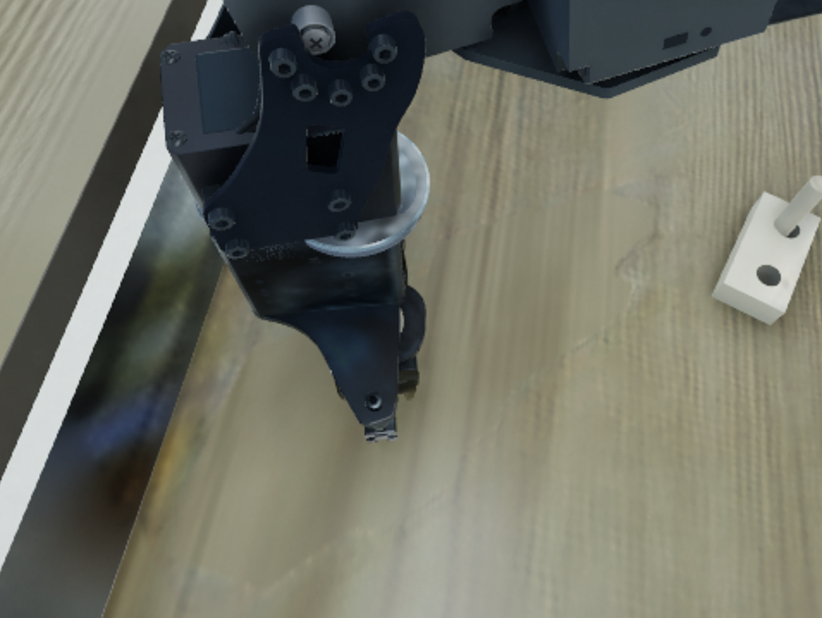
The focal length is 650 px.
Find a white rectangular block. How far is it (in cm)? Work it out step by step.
Location: (755, 281)
Edge pixels: (736, 244), (799, 272)
Apparent span = sqrt((799 - 736)**2 + (272 - 244)**2) = 69 px
Physical span ~ 3.1 cm
Distance from the camera = focal length * physical span / apparent span = 650 * 3.1 / 69 = 29.2 cm
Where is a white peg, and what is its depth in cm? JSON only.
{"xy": [812, 195], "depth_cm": 28.4}
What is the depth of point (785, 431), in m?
0.284
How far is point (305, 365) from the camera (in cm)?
28.6
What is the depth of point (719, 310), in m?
0.308
